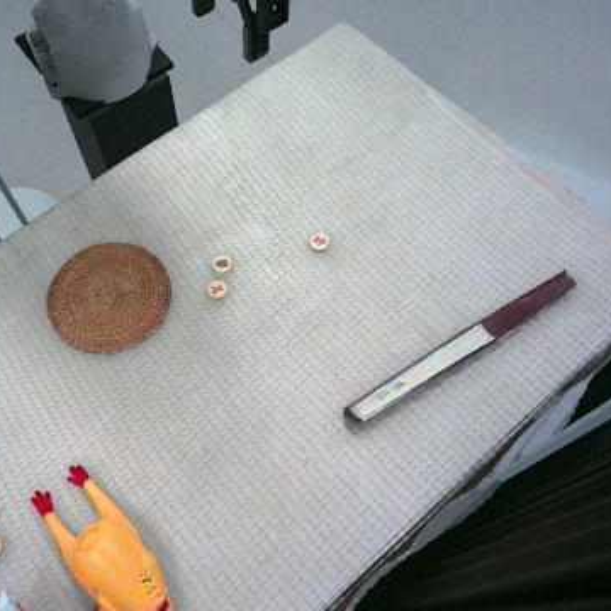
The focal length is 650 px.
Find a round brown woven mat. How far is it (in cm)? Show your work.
Position in the image: (97, 297)
Opposite edges: (46, 298), (171, 298)
Apparent size = 171 − 46 = 125 px
Physical size ≈ 15.9 cm
Depth = focal length × physical size / apparent size = 650 × 15.9 / 125 = 82.7 cm
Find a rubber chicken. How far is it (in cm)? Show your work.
Position in the image: (124, 559)
Opposite edges: (69, 571), (135, 529)
Apparent size = √((135 − 69)² + (571 − 529)²) = 78 px
Physical size ≈ 8.1 cm
Depth = focal length × physical size / apparent size = 650 × 8.1 / 78 = 67.5 cm
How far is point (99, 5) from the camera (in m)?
0.84
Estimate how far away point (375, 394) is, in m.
0.72
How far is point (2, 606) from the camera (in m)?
0.62
